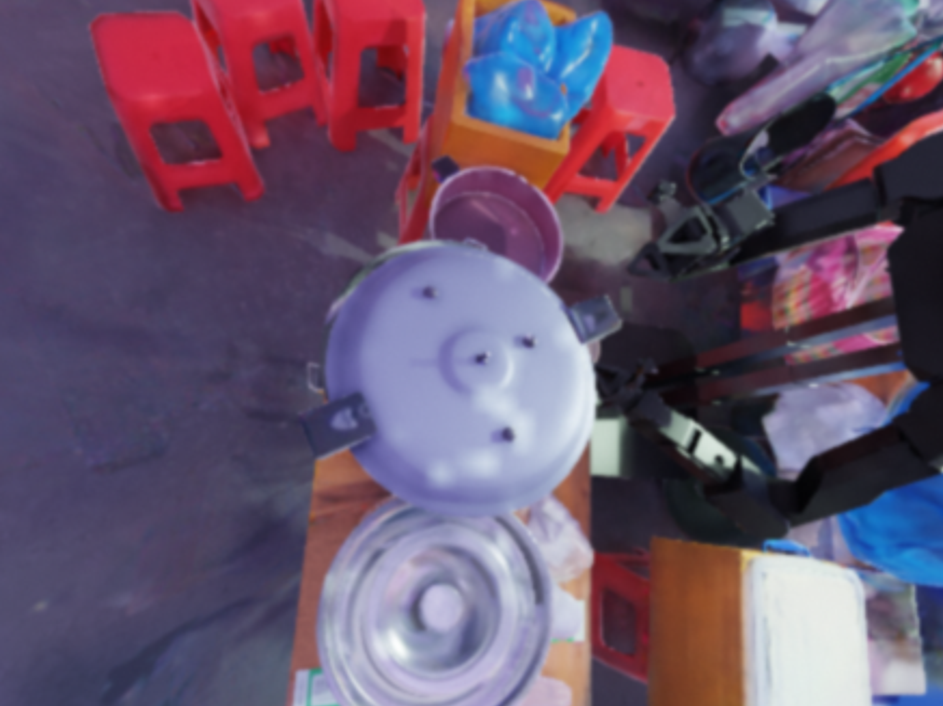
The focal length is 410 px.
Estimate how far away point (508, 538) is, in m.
0.59
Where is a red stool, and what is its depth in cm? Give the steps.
Position in the image: (134, 70)
Opposite edges: (123, 131), (224, 86)
Size in the image = sqrt((224 - 123)^2 + (131 - 86)^2) = 111 px
Real size: about 32.9 cm
Depth = focal length * real size / size in the image = 410 * 32.9 / 111 = 121.5 cm
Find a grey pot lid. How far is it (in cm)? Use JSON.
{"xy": [430, 404], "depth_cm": 46.1}
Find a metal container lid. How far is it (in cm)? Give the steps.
Position in the image: (408, 584)
Opposite edges: (317, 612), (550, 643)
Size in the image = sqrt((550 - 317)^2 + (643 - 612)^2) = 235 px
Real size: about 31.3 cm
Depth = focal length * real size / size in the image = 410 * 31.3 / 235 = 54.6 cm
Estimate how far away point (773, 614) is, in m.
0.94
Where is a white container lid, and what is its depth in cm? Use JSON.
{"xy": [786, 672], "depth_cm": 92.0}
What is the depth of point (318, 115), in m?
1.68
